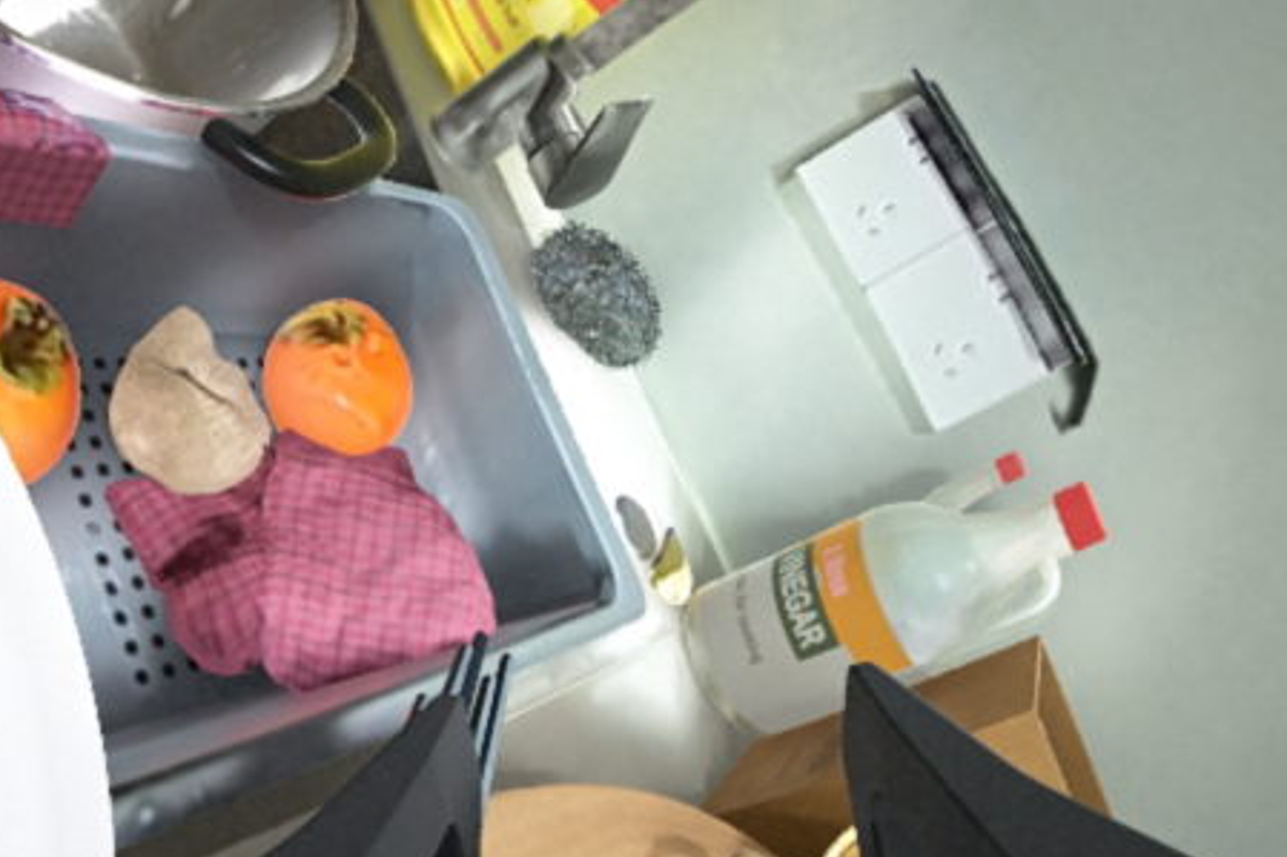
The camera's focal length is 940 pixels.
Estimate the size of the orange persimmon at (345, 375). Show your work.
Actual size ≈ 7.4 cm
Endpoints: (266, 349), (412, 398)
Size in pixels = sqrt((412 - 266)^2 + (398 - 349)^2) = 154 px
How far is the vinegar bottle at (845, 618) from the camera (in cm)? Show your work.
Actual size ≈ 19.4 cm
Endpoints: (702, 681), (1060, 524)
Size in pixels = sqrt((1060 - 702)^2 + (681 - 524)^2) = 391 px
Depth = focal length * actual size / size in pixels = 940 * 19.4 / 391 = 46.6 cm
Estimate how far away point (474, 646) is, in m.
0.241
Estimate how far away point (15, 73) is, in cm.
25.9
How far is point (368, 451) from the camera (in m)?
0.422
